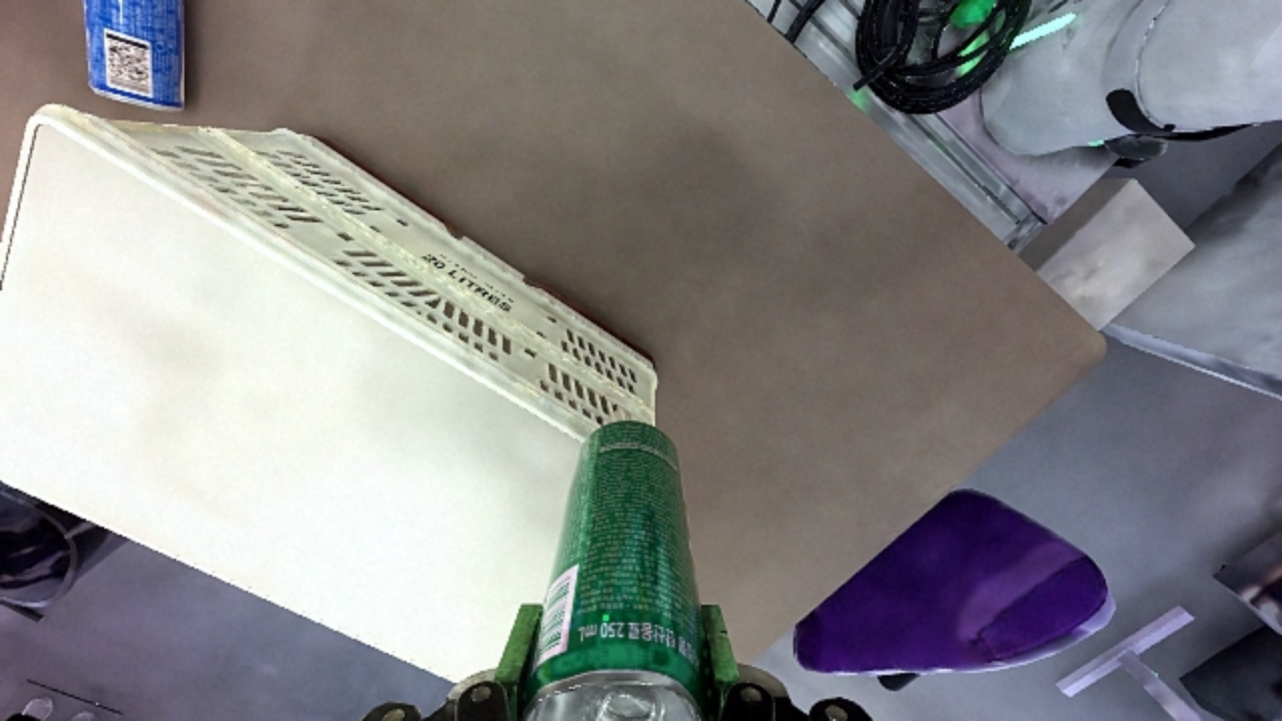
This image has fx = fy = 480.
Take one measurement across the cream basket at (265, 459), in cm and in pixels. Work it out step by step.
True size ≈ 32.3 cm
Edges: (208, 572), (384, 176)
Size in pixels = sqrt((384 - 208)^2 + (572 - 176)^2) = 433 px
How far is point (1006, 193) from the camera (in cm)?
55.8
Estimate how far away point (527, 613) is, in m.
0.155
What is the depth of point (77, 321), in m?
0.268
